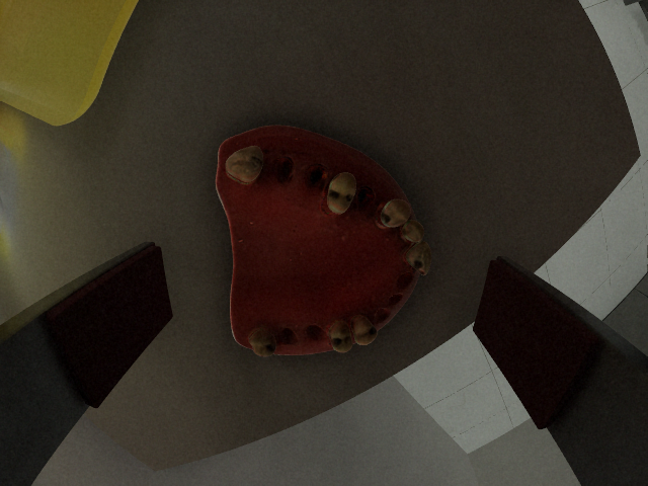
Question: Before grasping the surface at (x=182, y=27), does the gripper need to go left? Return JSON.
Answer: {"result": true}

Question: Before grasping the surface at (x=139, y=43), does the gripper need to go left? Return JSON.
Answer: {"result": true}

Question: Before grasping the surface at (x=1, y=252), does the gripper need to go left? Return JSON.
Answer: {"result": true}

